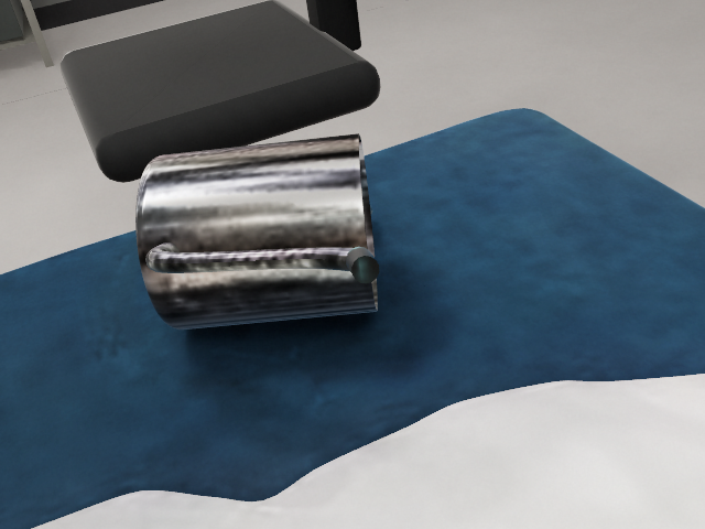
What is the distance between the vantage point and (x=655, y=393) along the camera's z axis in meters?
0.233

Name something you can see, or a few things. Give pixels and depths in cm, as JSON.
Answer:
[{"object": "shiny silver metal container", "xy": [307, 220], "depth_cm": 24.8}]

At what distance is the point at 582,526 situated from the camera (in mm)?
198

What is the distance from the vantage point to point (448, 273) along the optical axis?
0.305 meters

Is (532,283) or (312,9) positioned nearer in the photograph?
(532,283)

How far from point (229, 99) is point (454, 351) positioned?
82.3 centimetres

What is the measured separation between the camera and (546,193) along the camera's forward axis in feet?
1.131

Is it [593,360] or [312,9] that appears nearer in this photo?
[593,360]

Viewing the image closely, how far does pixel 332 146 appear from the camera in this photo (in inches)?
10.30

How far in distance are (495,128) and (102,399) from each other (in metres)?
0.245

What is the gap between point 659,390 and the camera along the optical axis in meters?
0.234

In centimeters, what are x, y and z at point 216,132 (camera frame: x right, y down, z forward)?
(-18.4, -17.8, 101.0)

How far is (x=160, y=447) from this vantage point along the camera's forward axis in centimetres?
24.9

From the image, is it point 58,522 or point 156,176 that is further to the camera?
point 156,176

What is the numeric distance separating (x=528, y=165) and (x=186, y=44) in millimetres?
982

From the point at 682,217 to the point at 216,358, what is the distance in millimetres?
203

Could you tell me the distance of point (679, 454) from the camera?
21.2cm

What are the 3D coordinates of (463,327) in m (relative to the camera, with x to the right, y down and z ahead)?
(0.041, 0.024, 0.278)
